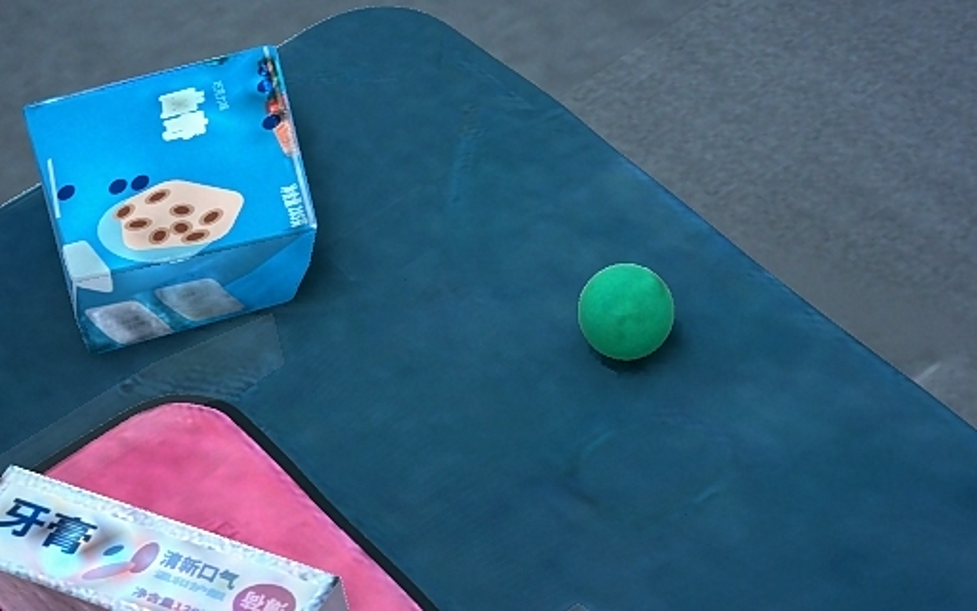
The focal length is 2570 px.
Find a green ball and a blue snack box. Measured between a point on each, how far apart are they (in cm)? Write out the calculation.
Green ball: pixel (634, 296), depth ≈ 133.0 cm
Blue snack box: pixel (187, 146), depth ≈ 144.6 cm
Offset across the image ≈ 25.9 cm
Depth offset = 144.6 - 133.0 = 11.6 cm
Total distance = √(offset across the image² + depth offset²) = √(25.9² + 11.6²) = 28.4 cm
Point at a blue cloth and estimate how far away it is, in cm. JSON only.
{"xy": [249, 363], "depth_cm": 139.3}
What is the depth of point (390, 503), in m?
1.31
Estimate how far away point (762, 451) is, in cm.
130.7
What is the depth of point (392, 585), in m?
1.27
